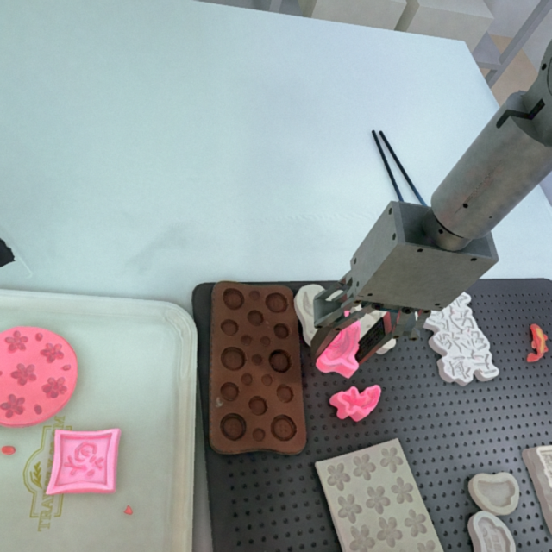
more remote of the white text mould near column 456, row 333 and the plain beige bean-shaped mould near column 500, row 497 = white text mould
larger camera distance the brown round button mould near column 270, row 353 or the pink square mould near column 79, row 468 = brown round button mould
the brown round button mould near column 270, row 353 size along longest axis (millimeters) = 207
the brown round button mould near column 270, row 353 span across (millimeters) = 111
